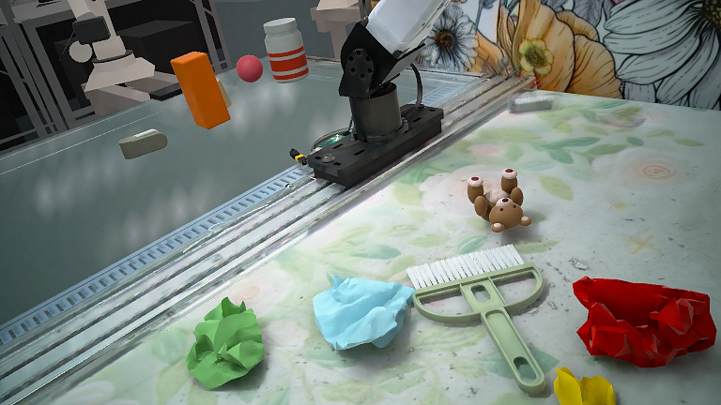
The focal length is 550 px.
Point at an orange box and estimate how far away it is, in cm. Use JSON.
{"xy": [197, 88], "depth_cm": 86.5}
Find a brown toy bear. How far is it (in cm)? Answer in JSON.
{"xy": [496, 207], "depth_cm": 49.9}
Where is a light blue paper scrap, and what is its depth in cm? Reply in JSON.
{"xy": [370, 301], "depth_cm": 43.8}
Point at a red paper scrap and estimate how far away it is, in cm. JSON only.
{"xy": [668, 332], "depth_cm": 34.1}
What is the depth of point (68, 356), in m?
0.467
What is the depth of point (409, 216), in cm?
56.8
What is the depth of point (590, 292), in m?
0.361
